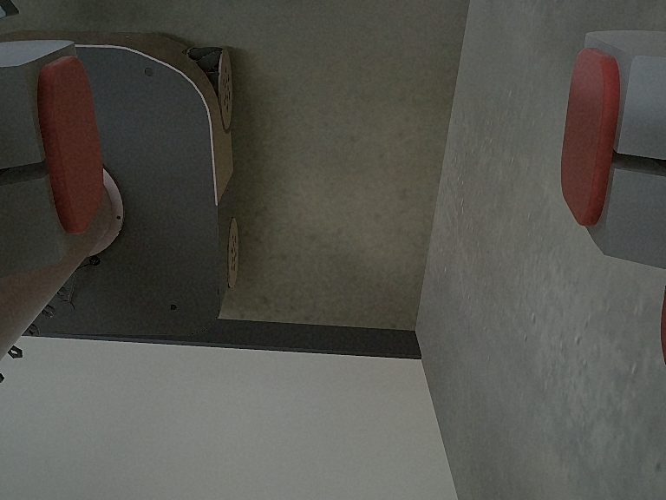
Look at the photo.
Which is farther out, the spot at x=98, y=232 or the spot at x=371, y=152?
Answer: the spot at x=371, y=152
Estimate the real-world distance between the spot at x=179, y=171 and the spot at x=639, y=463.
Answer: ~0.8 meters
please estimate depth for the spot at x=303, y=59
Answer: ~1.2 meters
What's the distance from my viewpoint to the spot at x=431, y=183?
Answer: ~1.3 meters
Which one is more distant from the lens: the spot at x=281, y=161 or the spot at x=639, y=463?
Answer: the spot at x=281, y=161
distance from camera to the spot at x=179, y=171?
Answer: ~1.0 meters
